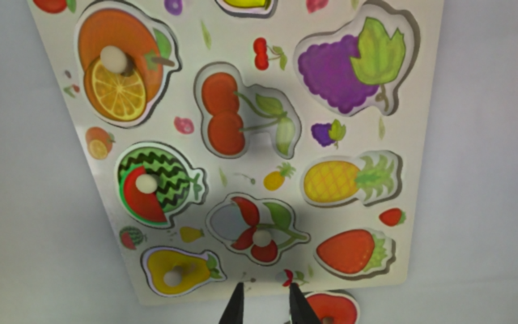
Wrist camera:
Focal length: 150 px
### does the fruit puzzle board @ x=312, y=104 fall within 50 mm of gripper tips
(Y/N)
N

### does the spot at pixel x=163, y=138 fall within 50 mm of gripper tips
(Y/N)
N

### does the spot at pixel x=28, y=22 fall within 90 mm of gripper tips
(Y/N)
N

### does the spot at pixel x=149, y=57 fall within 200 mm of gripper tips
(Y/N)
Y

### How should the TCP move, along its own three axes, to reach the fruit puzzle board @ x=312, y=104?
right by 28 mm / up by 105 mm / forward by 30 mm

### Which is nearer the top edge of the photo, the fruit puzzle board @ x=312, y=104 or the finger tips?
the fruit puzzle board @ x=312, y=104

